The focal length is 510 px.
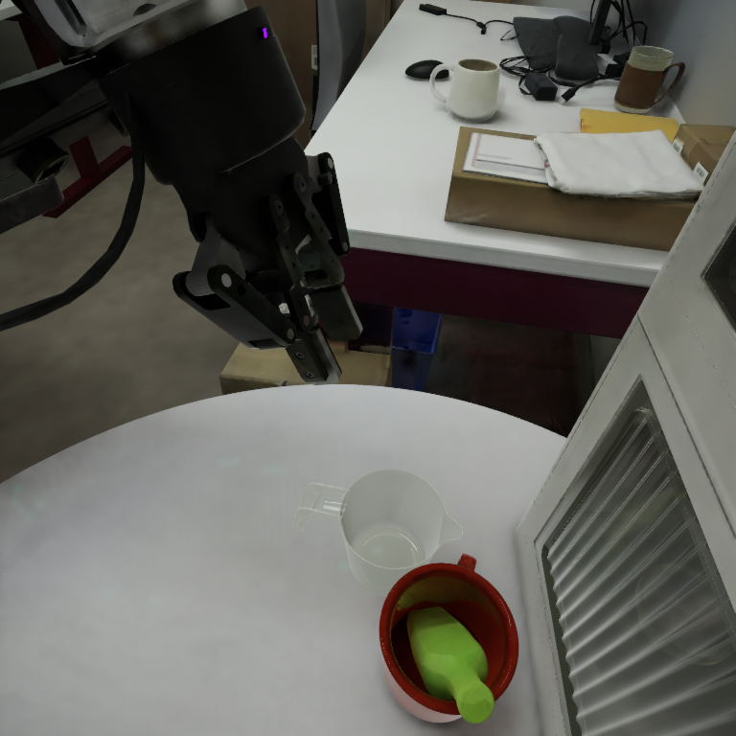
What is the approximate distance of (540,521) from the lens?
400 mm

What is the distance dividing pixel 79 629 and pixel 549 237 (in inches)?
30.19

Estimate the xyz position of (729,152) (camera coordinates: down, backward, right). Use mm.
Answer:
(-86, -203, 145)

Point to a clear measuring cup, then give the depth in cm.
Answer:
(379,526), 46.4 cm

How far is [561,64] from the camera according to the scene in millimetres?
1307

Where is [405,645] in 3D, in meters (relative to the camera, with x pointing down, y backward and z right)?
(0.218, -0.398, 0.030)

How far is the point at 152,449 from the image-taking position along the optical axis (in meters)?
0.518

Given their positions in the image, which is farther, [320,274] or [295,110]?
[320,274]

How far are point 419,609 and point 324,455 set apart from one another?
177mm

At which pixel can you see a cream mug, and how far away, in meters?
(468, 105), 1.068 meters

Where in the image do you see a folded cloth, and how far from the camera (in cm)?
(602, 166), 75.7 cm

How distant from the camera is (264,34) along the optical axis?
0.634ft

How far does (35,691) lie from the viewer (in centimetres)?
37.3

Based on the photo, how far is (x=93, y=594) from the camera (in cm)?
42.0

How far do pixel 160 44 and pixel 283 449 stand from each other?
0.396m

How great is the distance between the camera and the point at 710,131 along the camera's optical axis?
2.482 feet

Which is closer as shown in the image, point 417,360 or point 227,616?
point 227,616

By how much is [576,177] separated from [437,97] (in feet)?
1.723

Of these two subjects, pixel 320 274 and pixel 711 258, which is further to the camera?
pixel 320 274

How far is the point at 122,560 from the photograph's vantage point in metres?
0.440
